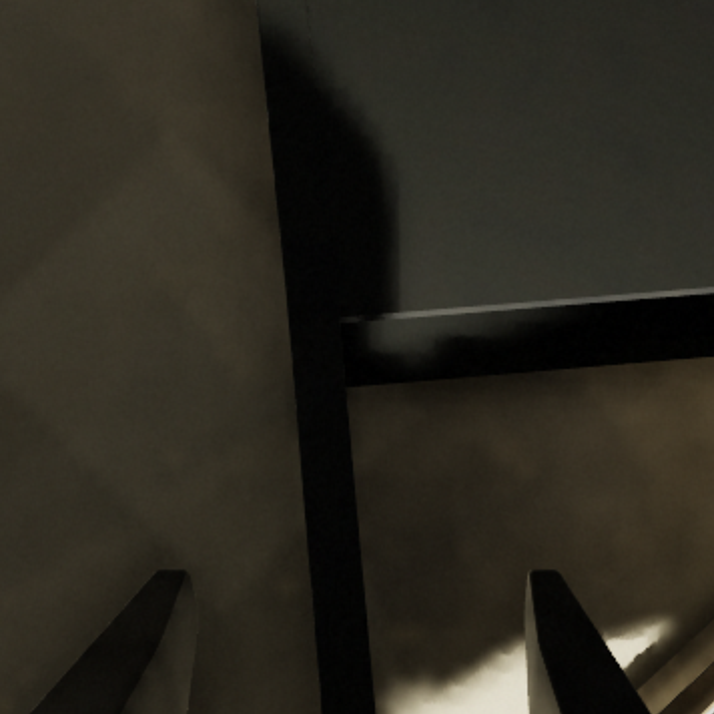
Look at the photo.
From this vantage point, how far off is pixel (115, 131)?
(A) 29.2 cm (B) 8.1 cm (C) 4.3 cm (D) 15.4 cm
(D) 15.4 cm
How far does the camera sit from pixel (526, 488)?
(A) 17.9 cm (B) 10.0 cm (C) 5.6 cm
(A) 17.9 cm
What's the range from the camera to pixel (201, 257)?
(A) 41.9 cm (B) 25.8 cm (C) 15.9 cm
(C) 15.9 cm
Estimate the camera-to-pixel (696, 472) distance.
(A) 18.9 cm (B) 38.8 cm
(A) 18.9 cm
